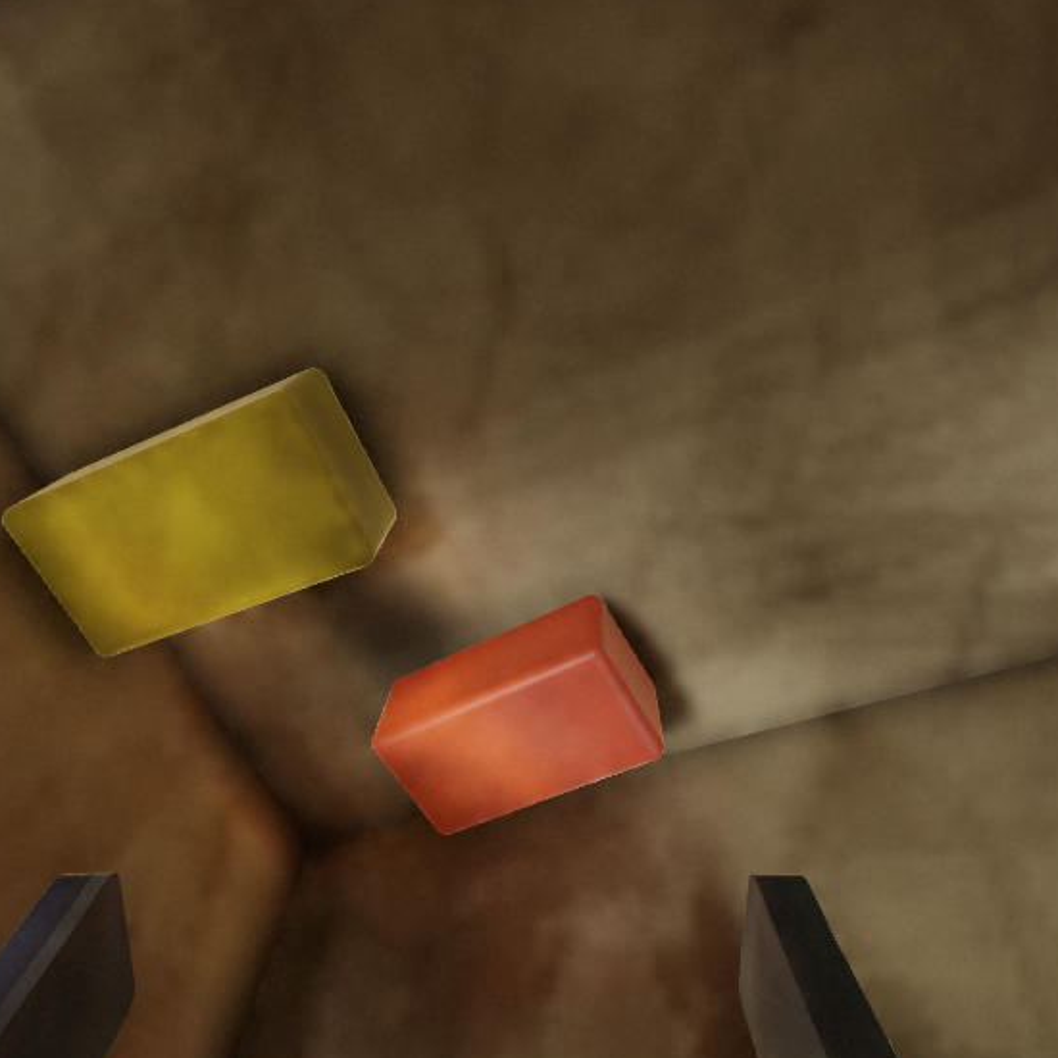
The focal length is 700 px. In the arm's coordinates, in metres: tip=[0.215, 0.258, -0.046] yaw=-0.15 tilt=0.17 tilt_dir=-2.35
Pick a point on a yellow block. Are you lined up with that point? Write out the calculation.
Yellow block: pixel (208, 547)
Spot straight below the gripper: (472, 706)
Gap right in the image ≈ -0.048 m
Gap up in the image ≈ 0.032 m
Image right, in the arm's axes = (cos(yaw), sin(yaw)) = (cos(-0.15), sin(-0.15)) = (0.989, -0.149)
Image up, in the arm's axes = (-sin(yaw), cos(yaw)) = (0.149, 0.989)
Move = gap right × image right + gap up × image up = -0.048 × (0.989, -0.149) + 0.032 × (0.149, 0.989) = (-0.043, 0.039) m
Target = tip + move = (0.215, 0.258) + (-0.043, 0.039) = (0.172, 0.297) m
Length of the move = √((-0.043)² + 0.039²) = 0.058 m
Lined up (within 0.02 m)? 0.058 ≥ 0.02, so no
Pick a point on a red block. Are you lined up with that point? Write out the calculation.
Red block: pixel (564, 710)
Spot straight below the gripper: (472, 706)
Gap right in the image ≈ 0.018 m
Gap up in the image ≈ 0.001 m
Image right, in the arm's axes = (cos(yaw), sin(yaw)) = (cos(-0.15), sin(-0.15)) = (0.989, -0.149)
Image up, in the arm's axes = (-sin(yaw), cos(yaw)) = (0.149, 0.989)
Move = gap right × image right + gap up × image up = 0.018 × (0.989, -0.149) + 0.001 × (0.149, 0.989) = (0.018, -0.002) m
Target = tip + move = (0.215, 0.258) + (0.018, -0.002) = (0.233, 0.256) m
Length of the move = √(0.018² + (-0.002)²) = 0.018 m
Lined up (within 0.02 m)? 0.018 < 0.02, so yes
